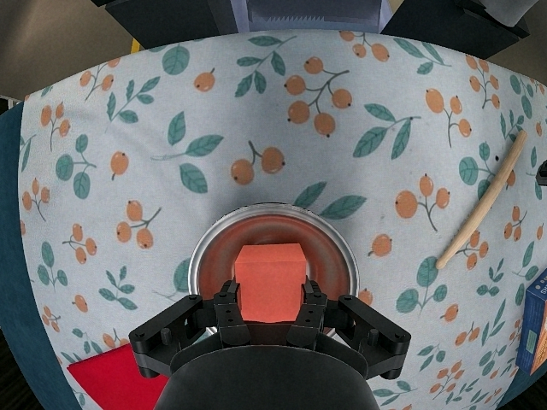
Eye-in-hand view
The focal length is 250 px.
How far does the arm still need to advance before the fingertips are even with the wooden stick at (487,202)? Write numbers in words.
One inch

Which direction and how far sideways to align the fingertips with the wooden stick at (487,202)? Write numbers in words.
Ten inches to the right

